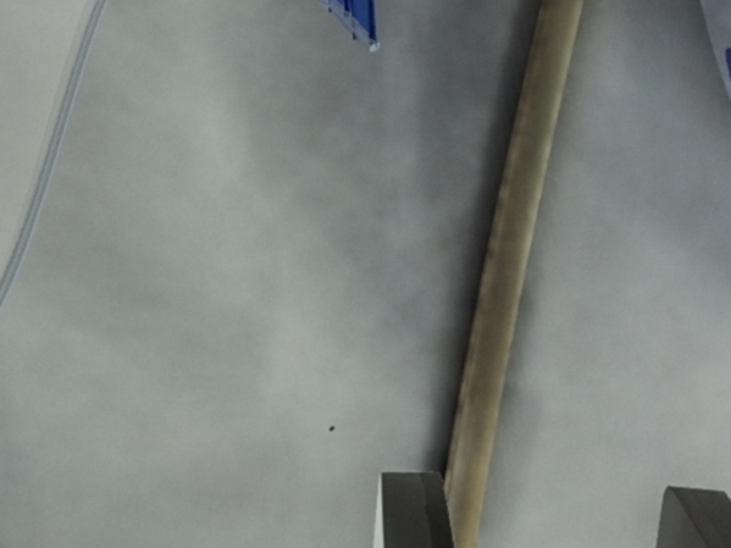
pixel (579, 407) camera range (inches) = 8
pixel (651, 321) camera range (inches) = 7
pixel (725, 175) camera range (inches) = 7
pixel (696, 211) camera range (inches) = 7
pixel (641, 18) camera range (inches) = 7
